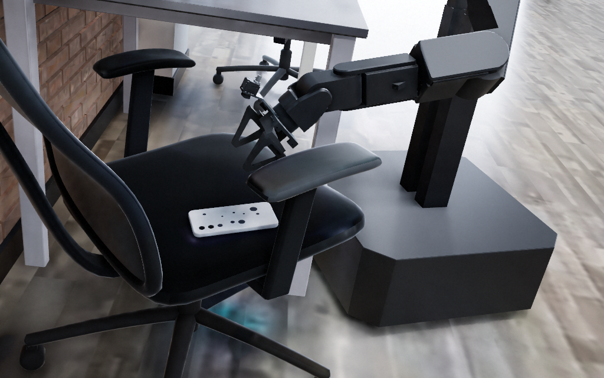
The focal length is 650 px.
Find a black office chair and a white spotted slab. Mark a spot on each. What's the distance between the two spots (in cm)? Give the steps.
Black office chair: at (120, 222), depth ≈ 105.4 cm
White spotted slab: at (262, 211), depth ≈ 127.2 cm
Difference across the image ≈ 21.7 cm
Depth difference = 127.2 - 105.4 = 21.8 cm
Distance = sqrt(difference across the image^2 + depth difference^2) = sqrt(21.7^2 + 21.8^2) = 30.8 cm
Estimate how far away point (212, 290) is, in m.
1.12
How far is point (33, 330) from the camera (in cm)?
153.7
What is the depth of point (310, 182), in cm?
103.0
